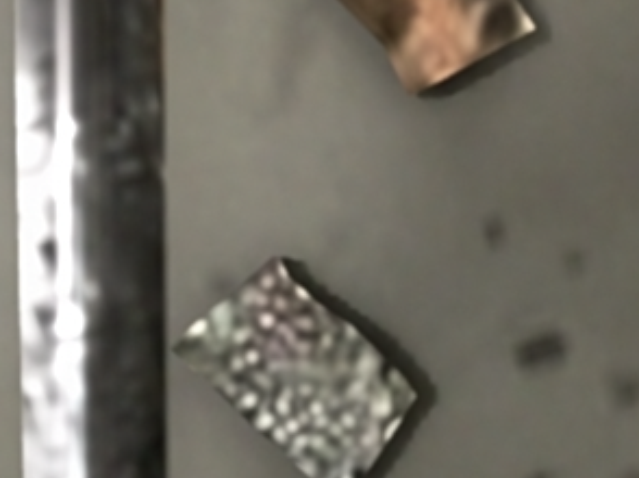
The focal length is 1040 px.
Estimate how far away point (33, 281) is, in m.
0.061
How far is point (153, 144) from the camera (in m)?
0.061
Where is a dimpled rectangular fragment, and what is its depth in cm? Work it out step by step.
Pixel: (296, 359)
Edge pixels: (221, 302), (381, 449)
Size in the image = sqrt((381 - 221)^2 + (449 - 302)^2) = 217 px
True size ≈ 3.0 cm
Distance = focal length * true size / size in the image = 1040 * 3.0 / 217 = 14.4 cm
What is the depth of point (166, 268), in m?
0.064
